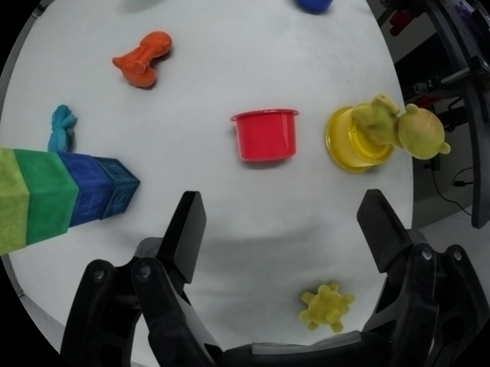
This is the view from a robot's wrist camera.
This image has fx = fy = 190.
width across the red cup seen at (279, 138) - 0.055 meters
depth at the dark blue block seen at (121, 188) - 0.174 meters
